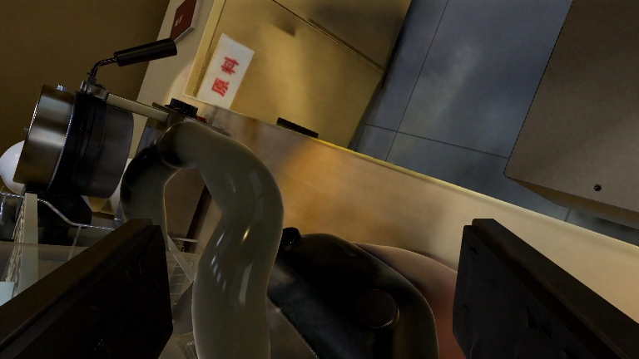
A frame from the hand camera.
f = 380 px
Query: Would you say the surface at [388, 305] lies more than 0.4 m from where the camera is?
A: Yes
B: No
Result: B
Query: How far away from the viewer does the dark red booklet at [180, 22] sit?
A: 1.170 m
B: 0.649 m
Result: A
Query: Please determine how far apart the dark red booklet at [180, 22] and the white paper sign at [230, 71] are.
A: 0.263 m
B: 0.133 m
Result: A
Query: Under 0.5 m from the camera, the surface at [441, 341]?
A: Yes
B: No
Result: A
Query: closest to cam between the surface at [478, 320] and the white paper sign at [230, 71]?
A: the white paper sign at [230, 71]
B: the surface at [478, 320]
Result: B
